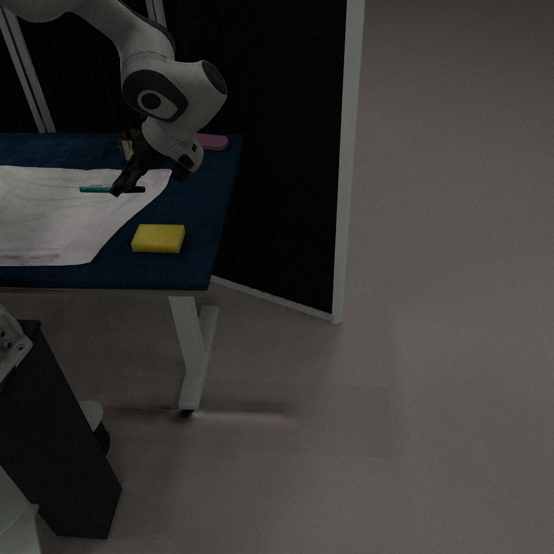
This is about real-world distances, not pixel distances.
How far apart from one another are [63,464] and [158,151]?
0.710 meters

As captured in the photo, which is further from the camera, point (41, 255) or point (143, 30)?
point (41, 255)

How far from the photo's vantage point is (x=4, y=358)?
3.156 ft

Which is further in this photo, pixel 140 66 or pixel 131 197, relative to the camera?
pixel 131 197

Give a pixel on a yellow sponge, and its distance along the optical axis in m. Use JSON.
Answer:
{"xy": [167, 233], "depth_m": 1.190}

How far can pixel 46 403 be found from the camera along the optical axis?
3.609 feet

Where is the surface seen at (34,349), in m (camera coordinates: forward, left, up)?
(1.048, 0.471, -0.140)

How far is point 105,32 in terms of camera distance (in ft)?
3.047

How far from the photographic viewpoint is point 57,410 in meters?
1.149

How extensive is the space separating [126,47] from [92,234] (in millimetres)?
454

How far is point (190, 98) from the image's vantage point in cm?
93.8

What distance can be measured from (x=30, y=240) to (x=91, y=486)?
2.032 feet

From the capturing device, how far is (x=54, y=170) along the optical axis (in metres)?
1.438

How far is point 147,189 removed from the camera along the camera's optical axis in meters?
1.357

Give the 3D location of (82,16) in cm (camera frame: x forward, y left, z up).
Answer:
(89.3, 32.2, 43.1)

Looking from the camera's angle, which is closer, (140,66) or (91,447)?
(140,66)

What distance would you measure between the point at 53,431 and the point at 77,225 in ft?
1.508

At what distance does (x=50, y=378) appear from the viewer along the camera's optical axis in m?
1.112
